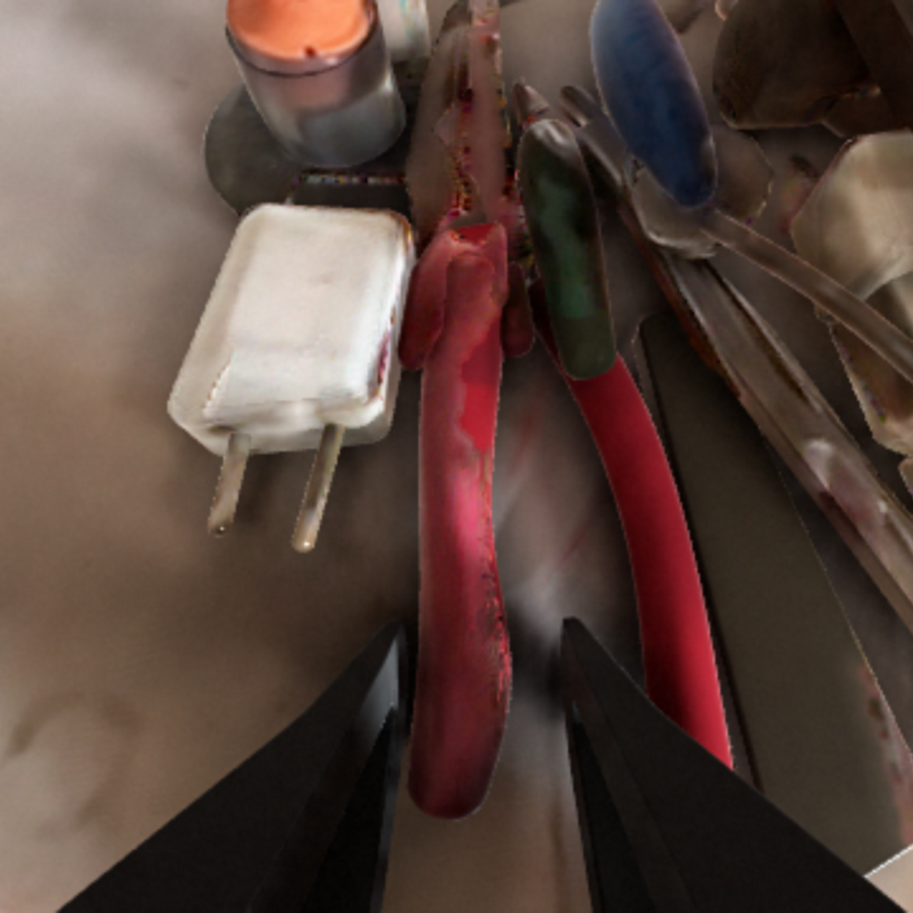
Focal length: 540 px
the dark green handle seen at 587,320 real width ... 0.016 m
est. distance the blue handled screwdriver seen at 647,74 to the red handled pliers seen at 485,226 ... 0.056 m
